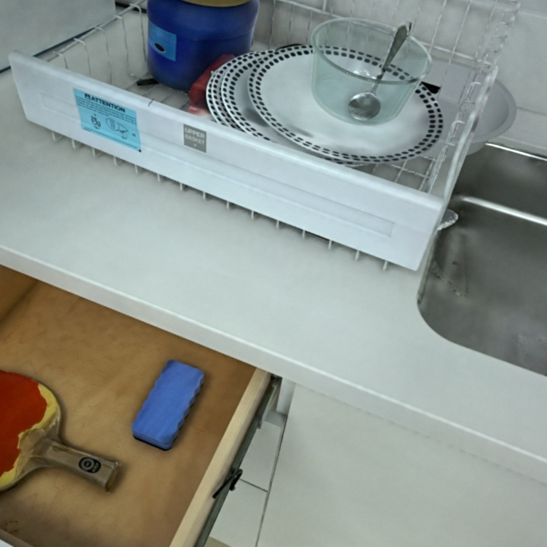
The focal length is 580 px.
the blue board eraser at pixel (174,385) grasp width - 2.2 in
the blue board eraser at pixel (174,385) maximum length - 4.3 in
